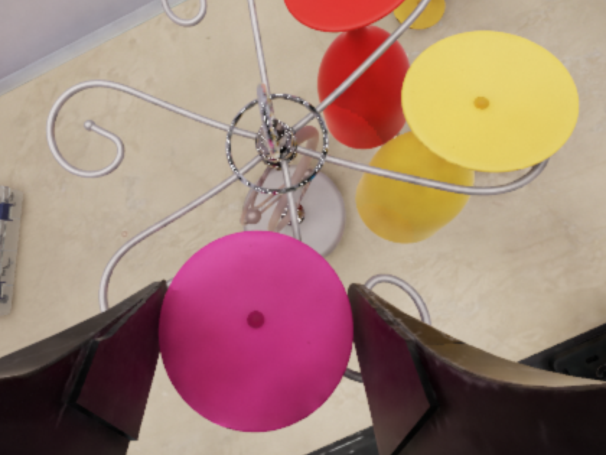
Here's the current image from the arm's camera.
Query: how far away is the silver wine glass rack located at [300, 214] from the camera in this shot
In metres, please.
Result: Roughly 0.480 m
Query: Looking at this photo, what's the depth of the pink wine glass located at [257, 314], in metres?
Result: Roughly 0.142 m
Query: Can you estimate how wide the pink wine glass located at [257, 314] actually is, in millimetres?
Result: Roughly 74 mm
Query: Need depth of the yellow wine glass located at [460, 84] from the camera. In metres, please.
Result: Roughly 0.171 m
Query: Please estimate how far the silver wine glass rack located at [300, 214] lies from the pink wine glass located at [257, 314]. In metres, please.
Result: Roughly 0.344 m
